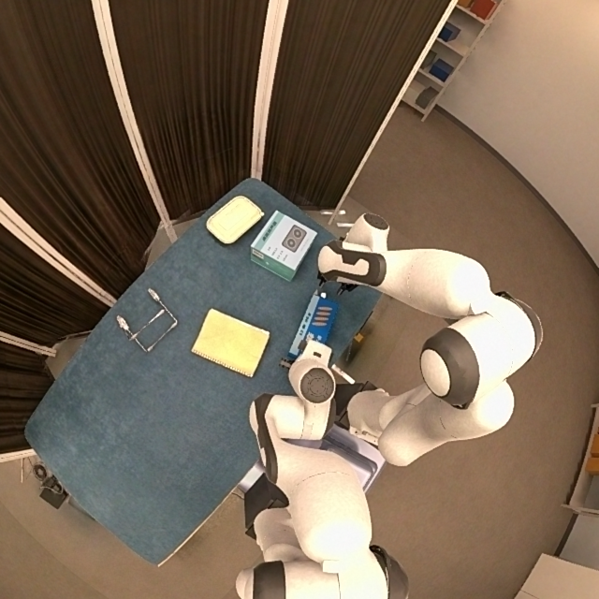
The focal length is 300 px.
Side to side, the width of the white teal product box @ (279, 239) is about seventeen centimetres.
Edge to edge, the tan notebook spans twenty-one centimetres.
